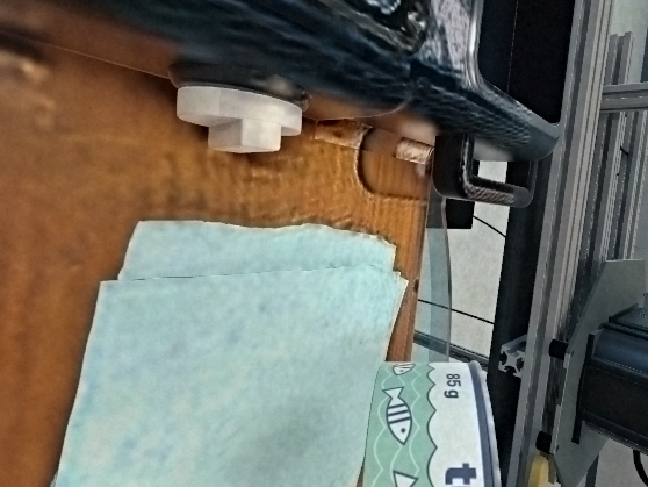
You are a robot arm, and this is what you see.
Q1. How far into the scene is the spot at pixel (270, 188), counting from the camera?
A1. 5.1 inches.

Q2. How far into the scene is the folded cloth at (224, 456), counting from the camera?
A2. 5.2 inches.

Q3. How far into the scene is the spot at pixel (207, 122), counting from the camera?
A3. 4.0 inches.

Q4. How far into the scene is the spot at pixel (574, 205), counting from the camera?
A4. 9.3 inches.

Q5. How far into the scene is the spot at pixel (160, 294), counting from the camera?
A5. 4.4 inches.

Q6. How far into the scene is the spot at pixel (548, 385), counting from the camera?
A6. 9.9 inches.

